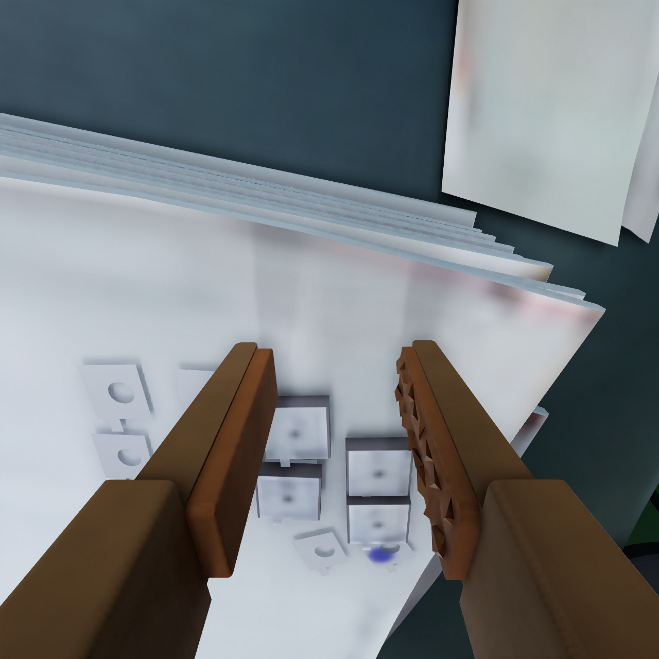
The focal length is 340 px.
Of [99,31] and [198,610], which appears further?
[99,31]

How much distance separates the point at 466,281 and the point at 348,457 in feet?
0.167

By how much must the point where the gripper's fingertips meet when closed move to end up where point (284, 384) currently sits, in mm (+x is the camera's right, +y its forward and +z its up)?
(-12, 15, -5)

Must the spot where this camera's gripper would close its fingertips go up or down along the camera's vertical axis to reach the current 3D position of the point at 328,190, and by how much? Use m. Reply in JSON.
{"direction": "up", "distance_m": 0.055}

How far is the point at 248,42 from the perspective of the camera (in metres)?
0.105

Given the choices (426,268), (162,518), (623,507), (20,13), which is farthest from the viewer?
(623,507)

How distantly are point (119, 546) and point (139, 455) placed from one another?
0.258 ft

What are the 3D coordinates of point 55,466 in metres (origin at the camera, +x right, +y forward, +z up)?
(-0.078, 0.097, -0.039)

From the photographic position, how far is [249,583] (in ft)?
0.392

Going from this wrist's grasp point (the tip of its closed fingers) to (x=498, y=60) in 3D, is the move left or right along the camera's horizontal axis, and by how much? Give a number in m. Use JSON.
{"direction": "right", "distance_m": 0.048}

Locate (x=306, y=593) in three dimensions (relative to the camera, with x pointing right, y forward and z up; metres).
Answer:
(-0.008, 0.122, -0.094)

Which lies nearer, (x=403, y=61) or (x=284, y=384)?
(x=284, y=384)

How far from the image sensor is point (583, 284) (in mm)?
131

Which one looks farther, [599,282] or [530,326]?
[599,282]

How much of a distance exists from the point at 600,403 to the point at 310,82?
0.174 metres

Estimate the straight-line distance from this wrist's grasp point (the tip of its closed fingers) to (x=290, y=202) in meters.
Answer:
0.055

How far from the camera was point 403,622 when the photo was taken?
21.9 centimetres

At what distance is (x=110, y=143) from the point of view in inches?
4.37

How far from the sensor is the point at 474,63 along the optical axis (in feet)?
0.327

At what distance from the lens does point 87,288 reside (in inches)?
2.90

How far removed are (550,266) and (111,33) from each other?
147 mm

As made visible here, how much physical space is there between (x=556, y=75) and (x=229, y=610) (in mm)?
210

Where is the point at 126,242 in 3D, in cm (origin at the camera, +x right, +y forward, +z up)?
(-4.1, 6.9, 1.8)

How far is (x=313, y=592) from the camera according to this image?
0.121m

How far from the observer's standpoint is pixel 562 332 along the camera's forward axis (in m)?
0.075

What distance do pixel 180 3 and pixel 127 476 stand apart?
5.48 inches

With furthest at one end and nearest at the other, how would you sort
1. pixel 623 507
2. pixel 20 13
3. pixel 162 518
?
1. pixel 623 507
2. pixel 20 13
3. pixel 162 518
